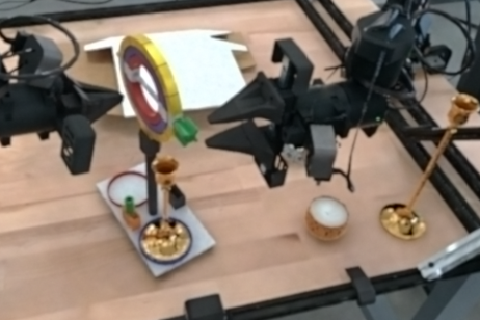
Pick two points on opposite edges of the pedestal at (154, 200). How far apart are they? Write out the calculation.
Real size ~ 9.9 cm
Opposite edges: (118, 220), (178, 187)
Size in the image = sqrt((178 - 118)**2 + (220 - 187)**2) = 68 px
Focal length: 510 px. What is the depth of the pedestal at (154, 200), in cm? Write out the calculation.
Depth = focal length * real size / size in the image = 510 * 9.9 / 68 = 74.2 cm
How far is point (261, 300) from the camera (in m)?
0.677
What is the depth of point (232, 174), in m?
0.833
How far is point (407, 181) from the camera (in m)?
0.832
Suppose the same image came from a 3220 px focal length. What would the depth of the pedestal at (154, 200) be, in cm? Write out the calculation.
Depth = focal length * real size / size in the image = 3220 * 9.9 / 68 = 468.8 cm
